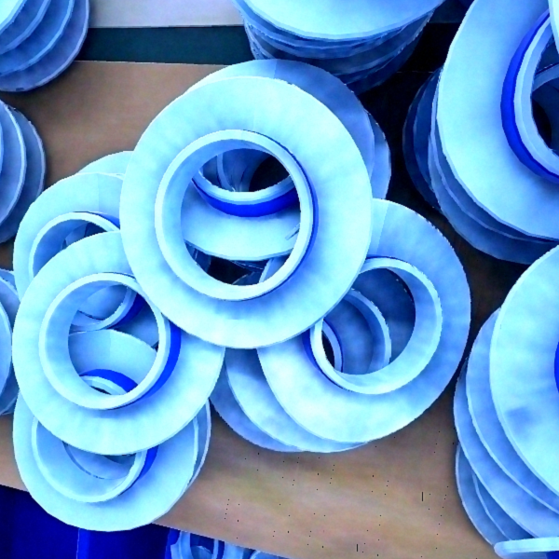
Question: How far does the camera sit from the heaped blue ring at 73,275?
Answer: 23.7 cm

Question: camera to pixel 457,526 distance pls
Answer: 27.9 cm

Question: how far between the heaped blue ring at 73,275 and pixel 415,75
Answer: 28.1 cm

